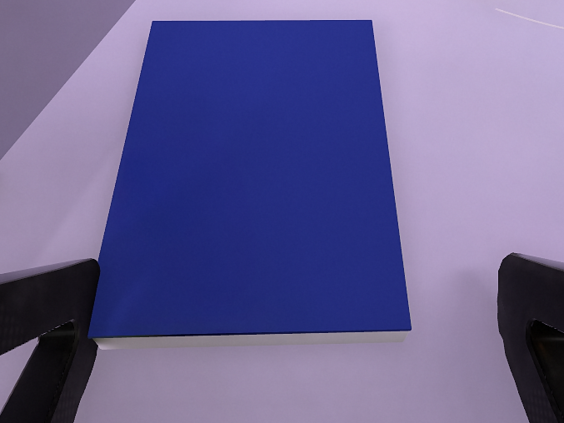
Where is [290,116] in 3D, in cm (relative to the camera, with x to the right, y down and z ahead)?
(0.2, -2.3, 12.9)

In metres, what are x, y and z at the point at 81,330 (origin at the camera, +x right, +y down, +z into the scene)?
(-0.036, 0.021, 0.095)

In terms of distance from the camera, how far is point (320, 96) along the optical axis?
133mm

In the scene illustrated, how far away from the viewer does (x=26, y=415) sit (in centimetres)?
8.4

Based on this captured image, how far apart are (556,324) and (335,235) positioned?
0.145 feet

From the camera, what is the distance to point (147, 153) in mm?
122

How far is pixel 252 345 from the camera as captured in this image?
10.6cm

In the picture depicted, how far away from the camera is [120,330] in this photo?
9.8 centimetres

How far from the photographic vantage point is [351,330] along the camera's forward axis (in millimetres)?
99

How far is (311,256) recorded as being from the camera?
108 millimetres

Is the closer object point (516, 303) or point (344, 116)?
point (516, 303)

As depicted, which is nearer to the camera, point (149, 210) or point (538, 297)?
point (538, 297)

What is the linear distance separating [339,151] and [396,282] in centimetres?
3.5

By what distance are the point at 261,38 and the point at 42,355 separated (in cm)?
9.7

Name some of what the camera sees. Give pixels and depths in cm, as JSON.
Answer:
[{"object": "blue box", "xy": [300, 199], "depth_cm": 11.6}]

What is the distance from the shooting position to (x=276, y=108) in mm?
131

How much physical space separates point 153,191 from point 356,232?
45 millimetres
